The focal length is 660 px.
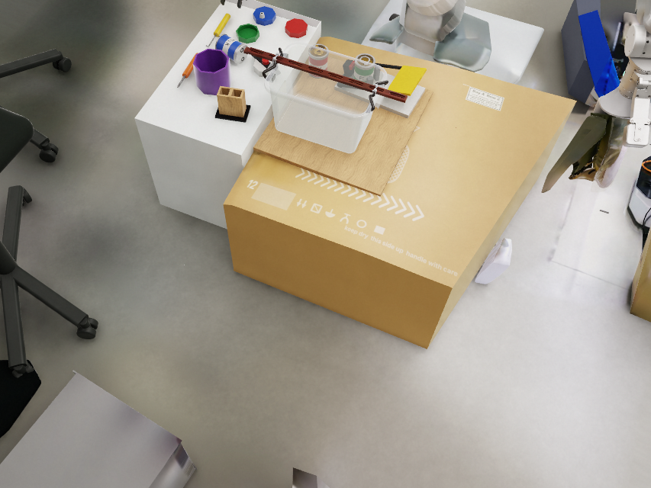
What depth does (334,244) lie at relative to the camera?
4.970 ft

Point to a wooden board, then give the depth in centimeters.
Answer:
(374,151), 164.4 centimeters

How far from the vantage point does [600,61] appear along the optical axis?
2.127 meters

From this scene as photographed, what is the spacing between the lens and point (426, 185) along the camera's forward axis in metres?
1.600

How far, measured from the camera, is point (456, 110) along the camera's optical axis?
1.736m

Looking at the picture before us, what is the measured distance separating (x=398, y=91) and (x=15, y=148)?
0.894 metres

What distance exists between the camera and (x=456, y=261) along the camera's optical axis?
1493mm

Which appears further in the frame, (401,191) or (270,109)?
(270,109)

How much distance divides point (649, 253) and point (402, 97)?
76.1cm

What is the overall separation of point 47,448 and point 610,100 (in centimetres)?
134.5

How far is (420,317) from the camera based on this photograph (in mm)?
1622

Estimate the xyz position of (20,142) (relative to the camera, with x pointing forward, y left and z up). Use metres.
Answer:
(1.331, 0.621, 0.206)

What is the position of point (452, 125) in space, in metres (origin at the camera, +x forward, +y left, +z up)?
(1.708, -0.324, 0.304)

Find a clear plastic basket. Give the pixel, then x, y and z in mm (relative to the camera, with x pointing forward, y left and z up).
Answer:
(329, 101), at (1721, -10, 369)

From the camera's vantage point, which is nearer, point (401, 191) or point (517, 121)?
point (401, 191)

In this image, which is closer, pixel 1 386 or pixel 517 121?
pixel 1 386

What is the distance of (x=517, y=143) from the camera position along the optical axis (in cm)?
168.5

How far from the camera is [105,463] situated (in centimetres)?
131.9

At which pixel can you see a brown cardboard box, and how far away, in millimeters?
[415, 245], 1510 millimeters

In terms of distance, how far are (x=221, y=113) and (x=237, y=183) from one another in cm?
19.2
